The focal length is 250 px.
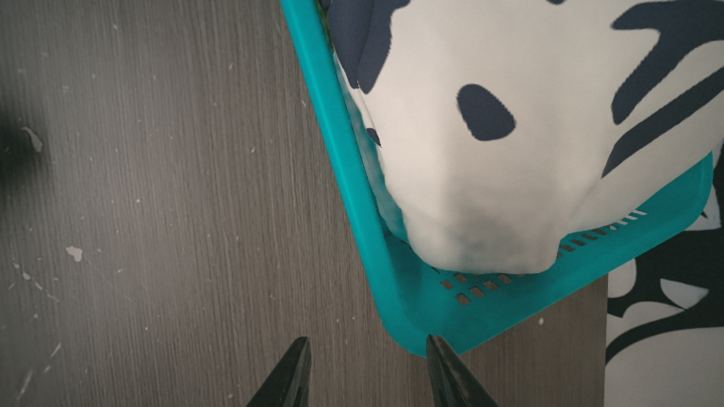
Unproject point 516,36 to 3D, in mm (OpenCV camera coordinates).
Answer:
(72, -79, 118)

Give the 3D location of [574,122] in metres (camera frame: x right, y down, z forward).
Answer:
(0.100, -0.038, 0.118)

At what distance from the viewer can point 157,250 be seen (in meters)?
0.180

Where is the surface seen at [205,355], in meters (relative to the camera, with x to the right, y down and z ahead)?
(-0.120, 0.116, 0.192)

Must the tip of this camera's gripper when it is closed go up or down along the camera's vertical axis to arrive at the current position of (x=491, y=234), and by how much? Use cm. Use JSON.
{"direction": "up", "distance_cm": 3.7}

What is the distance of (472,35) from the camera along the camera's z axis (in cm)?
11.5

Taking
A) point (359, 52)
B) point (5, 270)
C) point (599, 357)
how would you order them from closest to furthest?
point (359, 52)
point (5, 270)
point (599, 357)

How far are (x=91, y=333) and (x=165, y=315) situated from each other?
4.4cm

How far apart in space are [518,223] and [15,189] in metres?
0.297

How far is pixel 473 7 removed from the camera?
0.379 ft

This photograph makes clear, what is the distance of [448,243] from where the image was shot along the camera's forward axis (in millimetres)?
143

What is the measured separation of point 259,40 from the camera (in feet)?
0.624

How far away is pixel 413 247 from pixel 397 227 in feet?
0.108

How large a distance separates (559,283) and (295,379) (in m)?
0.151

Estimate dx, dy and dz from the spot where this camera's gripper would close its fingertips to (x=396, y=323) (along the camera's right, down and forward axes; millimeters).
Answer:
(13, 2, 24)

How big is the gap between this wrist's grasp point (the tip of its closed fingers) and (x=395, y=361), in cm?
17.5

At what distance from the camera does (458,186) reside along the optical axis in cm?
12.2

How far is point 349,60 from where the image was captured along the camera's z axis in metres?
0.108

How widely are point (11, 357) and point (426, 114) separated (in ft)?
0.963

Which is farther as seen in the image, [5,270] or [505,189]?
[5,270]

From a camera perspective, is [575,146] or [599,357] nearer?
[575,146]

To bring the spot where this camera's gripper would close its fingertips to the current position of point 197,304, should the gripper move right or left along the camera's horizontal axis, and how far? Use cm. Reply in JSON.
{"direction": "left", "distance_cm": 12.6}

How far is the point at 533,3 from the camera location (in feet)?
0.386

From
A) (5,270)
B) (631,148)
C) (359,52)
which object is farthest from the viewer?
(5,270)

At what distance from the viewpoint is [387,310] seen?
115mm

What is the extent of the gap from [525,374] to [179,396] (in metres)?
0.338
